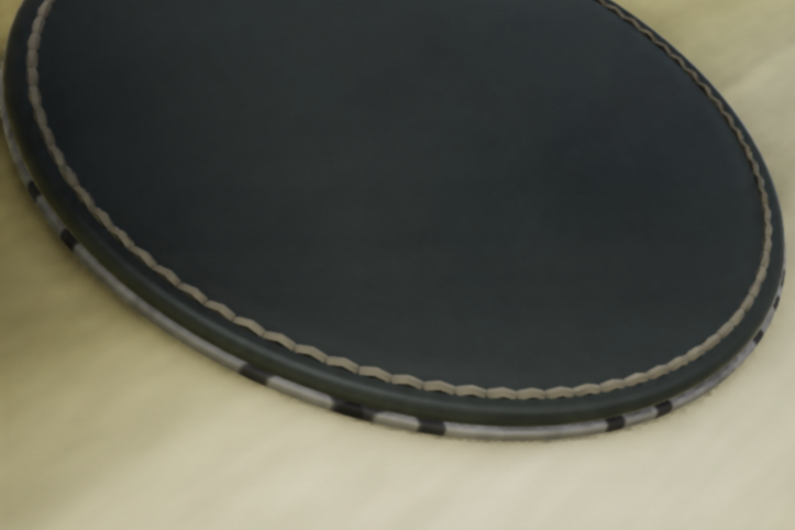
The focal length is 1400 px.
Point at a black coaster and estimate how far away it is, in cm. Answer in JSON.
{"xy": [287, 142], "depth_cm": 17.3}
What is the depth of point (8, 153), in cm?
16.1
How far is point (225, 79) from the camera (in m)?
0.18
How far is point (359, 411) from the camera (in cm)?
14.8
